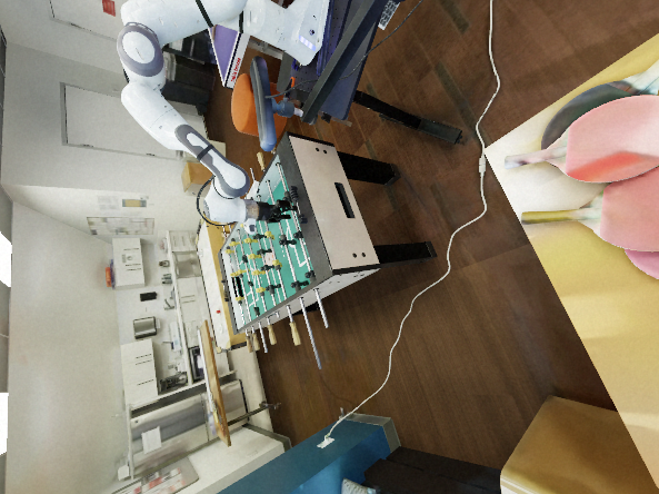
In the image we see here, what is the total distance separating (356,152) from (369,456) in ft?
7.221

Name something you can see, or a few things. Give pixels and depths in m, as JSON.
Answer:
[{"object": "white cable", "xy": [481, 164], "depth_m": 1.359}, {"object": "black paddle", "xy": [620, 91], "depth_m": 0.495}]

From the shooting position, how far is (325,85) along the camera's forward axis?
52.9cm

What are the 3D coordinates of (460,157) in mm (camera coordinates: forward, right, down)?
(1456, 707, -481)

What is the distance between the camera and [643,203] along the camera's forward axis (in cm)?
46.7

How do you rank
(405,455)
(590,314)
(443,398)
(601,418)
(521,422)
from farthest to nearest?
1. (405,455)
2. (443,398)
3. (521,422)
4. (601,418)
5. (590,314)

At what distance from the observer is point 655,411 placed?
47.1 cm

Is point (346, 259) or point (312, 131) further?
point (312, 131)

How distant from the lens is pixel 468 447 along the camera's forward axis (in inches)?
57.52

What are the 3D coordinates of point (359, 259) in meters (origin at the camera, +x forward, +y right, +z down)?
(1.134, 0.124, 0.064)

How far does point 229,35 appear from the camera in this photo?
2007mm

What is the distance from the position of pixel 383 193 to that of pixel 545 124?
1.282 metres

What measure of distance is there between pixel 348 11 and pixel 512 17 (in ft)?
2.886

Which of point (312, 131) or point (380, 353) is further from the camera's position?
point (312, 131)

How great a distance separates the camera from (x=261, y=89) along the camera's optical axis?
0.512 metres

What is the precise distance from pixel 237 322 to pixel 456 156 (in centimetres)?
188.8

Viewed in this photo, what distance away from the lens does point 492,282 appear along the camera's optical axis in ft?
4.425

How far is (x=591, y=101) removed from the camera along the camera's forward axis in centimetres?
52.3
